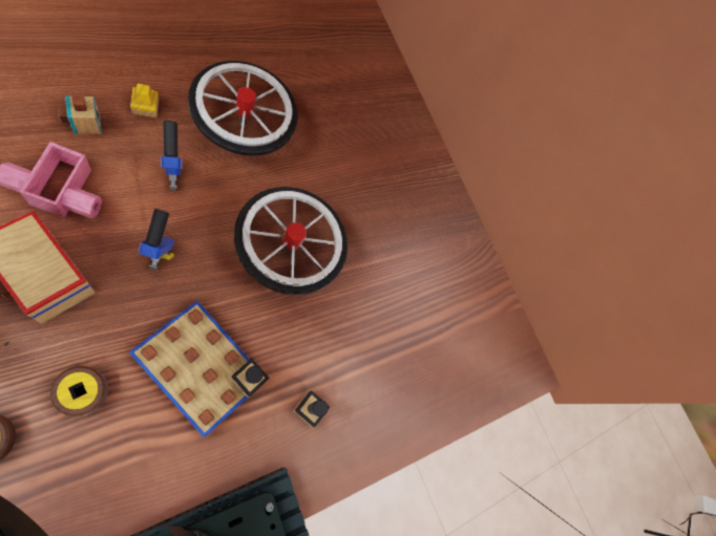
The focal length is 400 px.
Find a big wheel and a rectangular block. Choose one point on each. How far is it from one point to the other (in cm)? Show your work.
Big wheel: at (249, 255), depth ≈ 48.4 cm
Rectangular block: at (7, 247), depth ≈ 41.3 cm
Difference in the image plane ≈ 23.7 cm
Depth difference = 48.4 − 41.3 = 7.1 cm
Straight-line distance = √(difference in the image plane² + depth difference²) = √(23.7² + 7.1²) = 24.7 cm
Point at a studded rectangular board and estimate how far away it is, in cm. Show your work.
Pixel: (194, 386)
Opposite edges: (163, 326), (235, 409)
Span in pixels = √((235 − 163)² + (409 − 326)²) = 110 px
Actual span ≈ 12.7 cm
Depth = focal length × actual span / span in pixels = 400 × 12.7 / 110 = 46.2 cm
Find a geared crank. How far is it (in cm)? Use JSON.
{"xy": [158, 243], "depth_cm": 43.8}
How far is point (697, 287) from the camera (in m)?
0.428
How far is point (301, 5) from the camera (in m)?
0.680
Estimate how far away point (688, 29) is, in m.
0.375
